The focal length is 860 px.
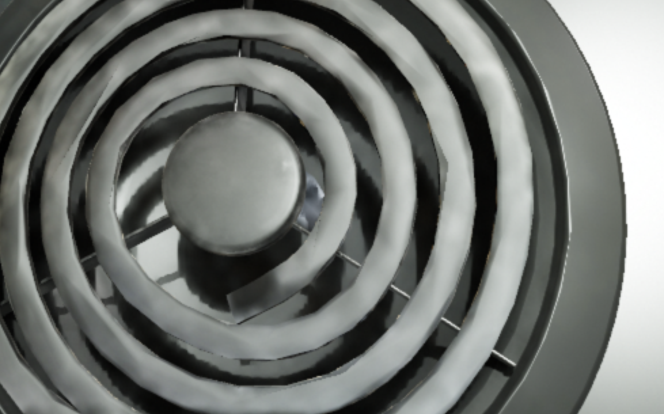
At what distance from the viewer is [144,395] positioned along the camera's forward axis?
9.52 inches

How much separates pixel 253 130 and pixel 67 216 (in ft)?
0.175

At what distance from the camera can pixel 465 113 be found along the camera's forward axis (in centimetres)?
23.9

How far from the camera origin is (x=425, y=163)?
0.824ft

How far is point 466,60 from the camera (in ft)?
0.689

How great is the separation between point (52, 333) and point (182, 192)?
0.158 feet

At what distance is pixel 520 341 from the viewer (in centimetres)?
21.0

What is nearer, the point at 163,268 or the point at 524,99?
the point at 524,99

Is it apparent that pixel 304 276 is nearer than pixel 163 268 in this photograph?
Yes

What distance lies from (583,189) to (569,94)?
24 millimetres

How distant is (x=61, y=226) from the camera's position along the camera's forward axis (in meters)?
0.217

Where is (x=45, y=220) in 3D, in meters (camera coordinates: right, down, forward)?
(-0.075, 0.004, 0.218)

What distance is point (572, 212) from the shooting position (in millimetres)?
210

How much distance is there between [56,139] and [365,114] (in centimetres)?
8.3

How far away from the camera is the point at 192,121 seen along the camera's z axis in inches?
10.57

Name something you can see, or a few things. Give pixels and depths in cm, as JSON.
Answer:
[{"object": "burner element", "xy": [213, 166], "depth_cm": 21.8}]

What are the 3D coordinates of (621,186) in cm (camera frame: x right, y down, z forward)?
(6.8, -0.5, 21.2)
